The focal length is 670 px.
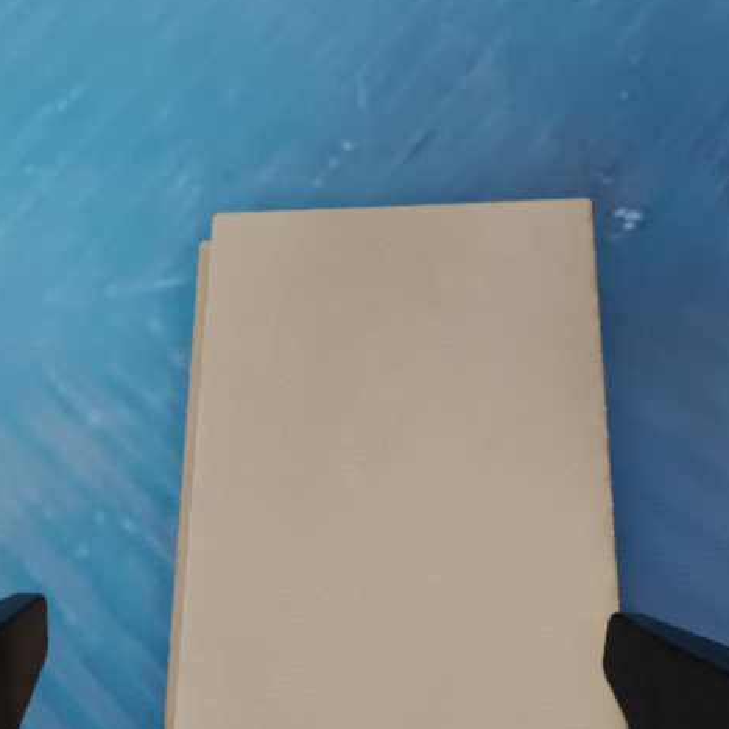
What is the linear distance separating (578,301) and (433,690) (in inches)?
4.32

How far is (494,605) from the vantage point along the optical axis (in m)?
0.169

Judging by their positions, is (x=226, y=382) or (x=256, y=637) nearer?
(x=256, y=637)

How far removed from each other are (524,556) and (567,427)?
3.6 cm

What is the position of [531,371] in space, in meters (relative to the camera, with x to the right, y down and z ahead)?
(0.044, 0.002, 0.187)

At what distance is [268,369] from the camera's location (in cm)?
18.8

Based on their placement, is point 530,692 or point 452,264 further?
point 452,264

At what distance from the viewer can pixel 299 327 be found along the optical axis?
192 mm

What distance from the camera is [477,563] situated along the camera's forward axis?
0.172m

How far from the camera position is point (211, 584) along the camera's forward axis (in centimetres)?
17.1

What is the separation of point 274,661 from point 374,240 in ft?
0.392

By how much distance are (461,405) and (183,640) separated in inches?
3.81

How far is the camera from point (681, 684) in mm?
89

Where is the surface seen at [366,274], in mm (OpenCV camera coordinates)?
(0, -25, 196)

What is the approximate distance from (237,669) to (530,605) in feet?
0.249

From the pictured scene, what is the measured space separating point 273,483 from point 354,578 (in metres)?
0.033

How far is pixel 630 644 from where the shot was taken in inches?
3.94

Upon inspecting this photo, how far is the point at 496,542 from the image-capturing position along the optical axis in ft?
0.570

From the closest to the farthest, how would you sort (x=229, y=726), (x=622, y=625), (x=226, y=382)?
(x=622, y=625)
(x=229, y=726)
(x=226, y=382)

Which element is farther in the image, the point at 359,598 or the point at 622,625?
the point at 359,598

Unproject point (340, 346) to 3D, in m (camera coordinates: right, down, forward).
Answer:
(-0.007, -0.005, 0.190)

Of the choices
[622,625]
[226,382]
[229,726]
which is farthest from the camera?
[226,382]

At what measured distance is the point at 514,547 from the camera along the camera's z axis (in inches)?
6.82
